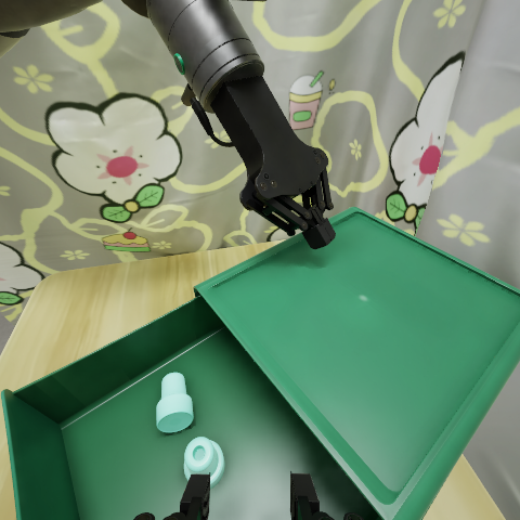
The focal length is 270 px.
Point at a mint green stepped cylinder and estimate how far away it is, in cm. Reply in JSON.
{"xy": [179, 415], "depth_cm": 19.9}
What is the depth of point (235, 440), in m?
0.207
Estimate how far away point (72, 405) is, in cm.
21.0
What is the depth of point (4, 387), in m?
0.393
